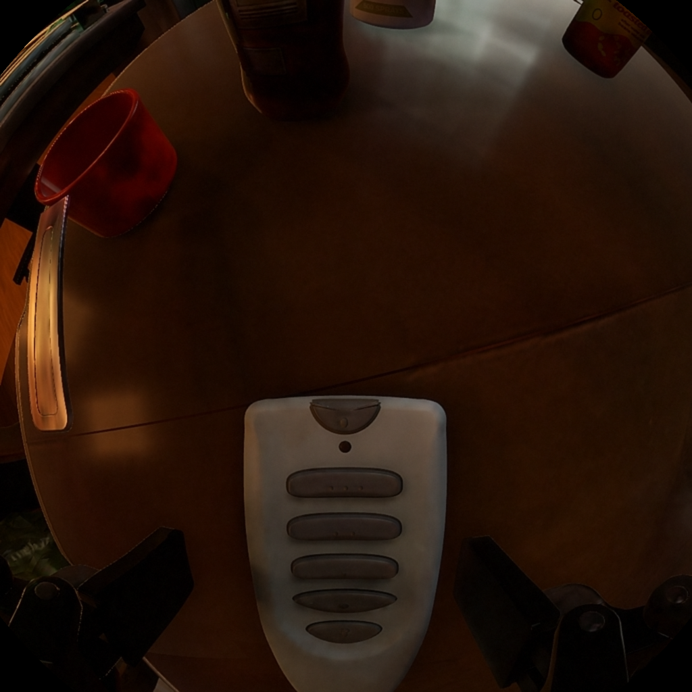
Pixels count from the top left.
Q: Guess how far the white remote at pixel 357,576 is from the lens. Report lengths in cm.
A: about 5.6 centimeters
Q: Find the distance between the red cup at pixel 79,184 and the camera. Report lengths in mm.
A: about 56 millimeters
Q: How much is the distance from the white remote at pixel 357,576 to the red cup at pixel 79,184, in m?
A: about 0.132 meters
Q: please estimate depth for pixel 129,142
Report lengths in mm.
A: about 62 millimeters
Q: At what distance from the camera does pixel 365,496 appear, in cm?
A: about 6.2 centimeters
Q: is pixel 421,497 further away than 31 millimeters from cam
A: yes
